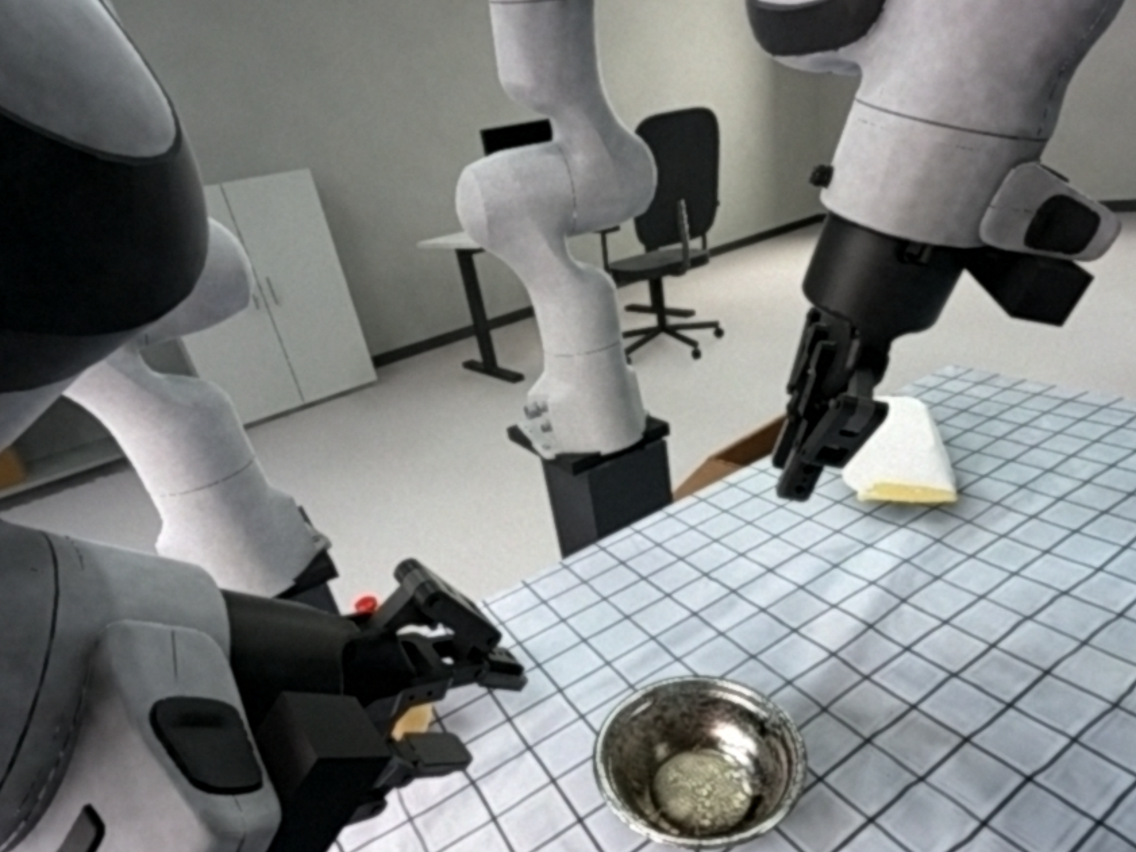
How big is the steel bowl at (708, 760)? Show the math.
Real size ≈ 13.2 cm
Edges: (592, 762), (807, 762)
Apparent size = 807 − 592 = 215 px
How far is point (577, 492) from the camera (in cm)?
94.3
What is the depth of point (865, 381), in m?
0.346
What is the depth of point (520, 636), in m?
0.612
